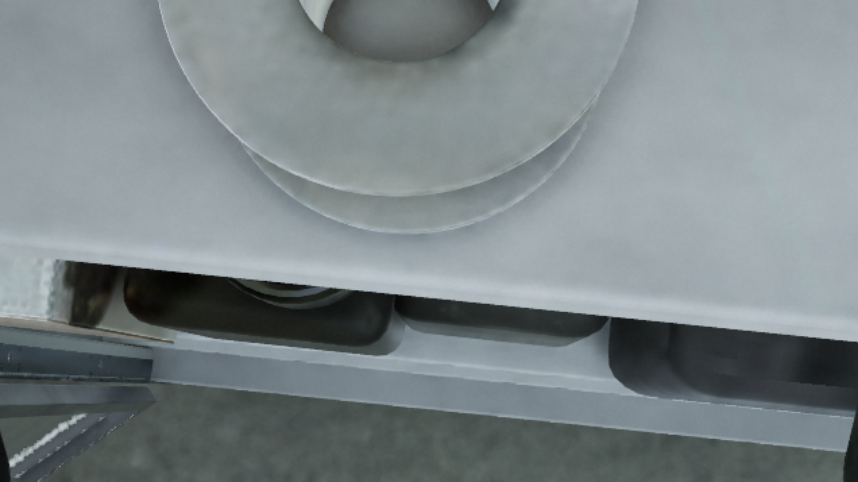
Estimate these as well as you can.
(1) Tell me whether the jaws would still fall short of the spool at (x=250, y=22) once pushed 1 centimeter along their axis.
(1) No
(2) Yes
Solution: 2
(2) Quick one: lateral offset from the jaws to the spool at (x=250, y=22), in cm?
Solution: 1.9 centimeters left.
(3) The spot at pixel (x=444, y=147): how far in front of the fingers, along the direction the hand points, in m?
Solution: 0.019 meters.
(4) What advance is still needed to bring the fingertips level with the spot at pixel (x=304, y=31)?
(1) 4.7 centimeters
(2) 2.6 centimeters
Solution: 2
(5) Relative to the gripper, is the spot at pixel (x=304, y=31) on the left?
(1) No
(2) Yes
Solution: 2
